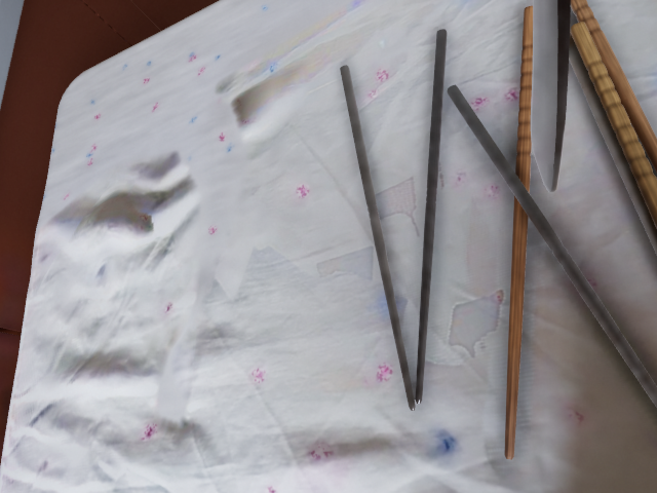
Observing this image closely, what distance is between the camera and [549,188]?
0.095 m

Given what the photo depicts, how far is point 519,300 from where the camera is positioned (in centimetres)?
24.0

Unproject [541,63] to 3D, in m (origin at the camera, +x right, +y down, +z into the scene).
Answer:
(0.030, -0.026, 0.072)

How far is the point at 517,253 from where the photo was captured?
0.247m

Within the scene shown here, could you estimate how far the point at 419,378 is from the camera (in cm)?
24.8

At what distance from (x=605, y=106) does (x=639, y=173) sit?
4.0cm

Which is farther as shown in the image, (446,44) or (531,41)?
(446,44)

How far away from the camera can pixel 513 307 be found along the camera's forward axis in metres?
0.240

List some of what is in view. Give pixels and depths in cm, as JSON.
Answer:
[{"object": "metal chopstick", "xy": [438, 49], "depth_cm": 30.9}, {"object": "wooden chopstick", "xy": [652, 185], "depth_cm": 23.1}]

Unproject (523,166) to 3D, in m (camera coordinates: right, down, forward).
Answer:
(0.100, -0.041, 0.260)

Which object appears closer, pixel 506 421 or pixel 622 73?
pixel 506 421

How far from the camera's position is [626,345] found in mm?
215

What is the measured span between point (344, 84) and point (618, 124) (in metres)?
0.162

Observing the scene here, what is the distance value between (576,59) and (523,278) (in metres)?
0.124

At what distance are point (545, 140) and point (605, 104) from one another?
7.97 inches

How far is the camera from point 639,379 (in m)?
0.211

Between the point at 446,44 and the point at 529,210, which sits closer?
the point at 529,210

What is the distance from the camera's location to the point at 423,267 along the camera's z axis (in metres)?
0.266
